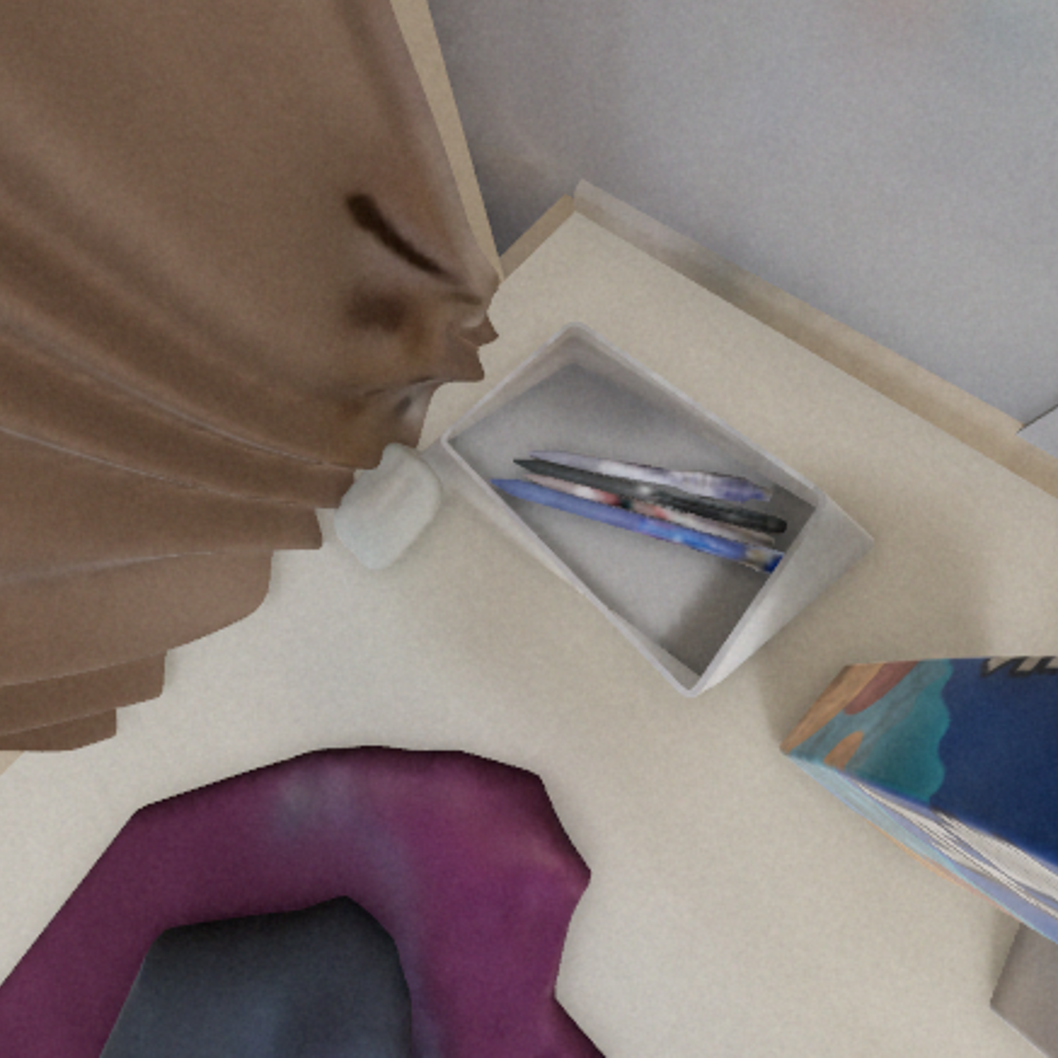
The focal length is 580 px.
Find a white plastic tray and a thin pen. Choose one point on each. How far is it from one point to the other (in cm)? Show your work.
White plastic tray: at (654, 604), depth ≈ 31.2 cm
Thin pen: at (545, 483), depth ≈ 34.1 cm
Offset in the image plane ≈ 8.6 cm
Depth offset = 34.1 − 31.2 = 2.9 cm
Straight-line distance = √(offset in the image plane² + depth offset²) = √(8.6² + 2.9²) = 9.1 cm
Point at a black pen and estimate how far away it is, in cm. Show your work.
Pixel: (710, 507)
Edges: (513, 460), (786, 528)
Apparent size = √((786 − 513)² + (528 − 460)²) = 281 px
Actual size ≈ 15.3 cm
Depth = focal length × actual size ÷ apparent size = 580 × 15.3 ÷ 281 = 31.6 cm
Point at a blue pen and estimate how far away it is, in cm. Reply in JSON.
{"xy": [541, 495], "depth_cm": 33.5}
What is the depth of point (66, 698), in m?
0.308
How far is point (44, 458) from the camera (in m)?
0.225
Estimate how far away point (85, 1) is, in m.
0.149
